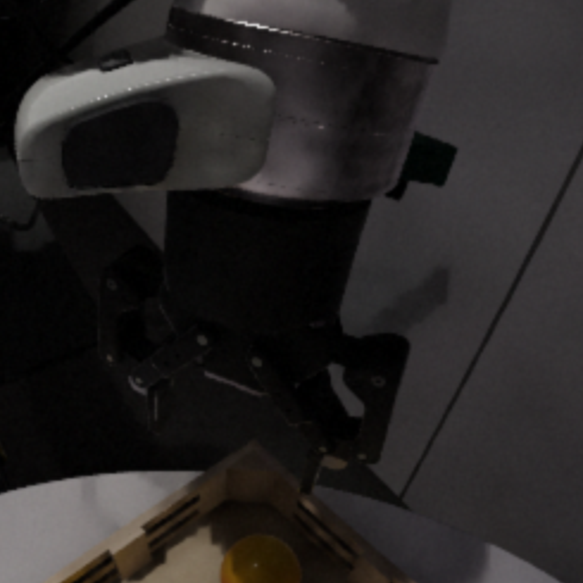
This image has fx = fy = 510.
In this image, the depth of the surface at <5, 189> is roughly 81.6 centimetres.
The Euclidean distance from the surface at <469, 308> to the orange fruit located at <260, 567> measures 77.4 centimetres.
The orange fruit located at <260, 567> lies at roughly 31.4 centimetres from the camera.
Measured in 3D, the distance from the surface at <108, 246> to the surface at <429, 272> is 151.8 centimetres.
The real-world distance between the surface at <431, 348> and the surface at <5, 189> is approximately 91.4 centimetres.
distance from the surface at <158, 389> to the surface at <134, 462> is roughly 114.7 centimetres
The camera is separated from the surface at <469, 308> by 97.1 centimetres.
